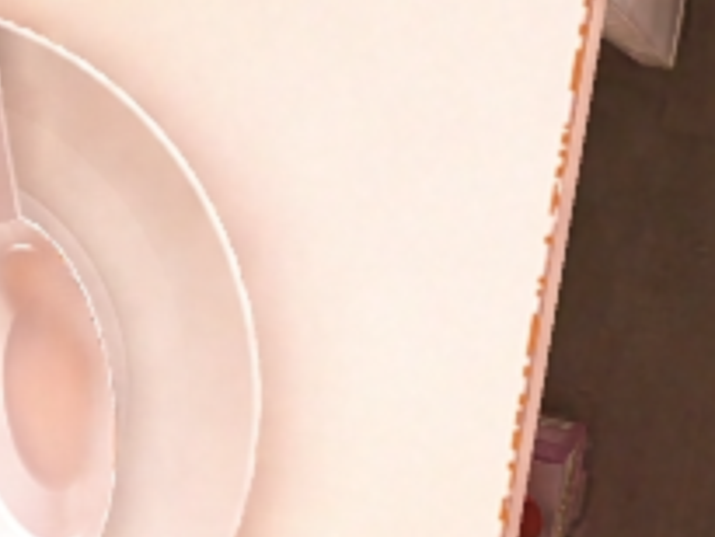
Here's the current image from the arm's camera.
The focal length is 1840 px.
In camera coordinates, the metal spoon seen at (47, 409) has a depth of 466 millimetres.
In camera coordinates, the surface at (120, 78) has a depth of 465 millimetres.
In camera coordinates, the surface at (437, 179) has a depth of 449 millimetres.
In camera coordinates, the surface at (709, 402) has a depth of 1255 millimetres.
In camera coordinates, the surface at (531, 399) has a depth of 458 millimetres.
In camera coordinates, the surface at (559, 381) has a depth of 1275 millimetres.
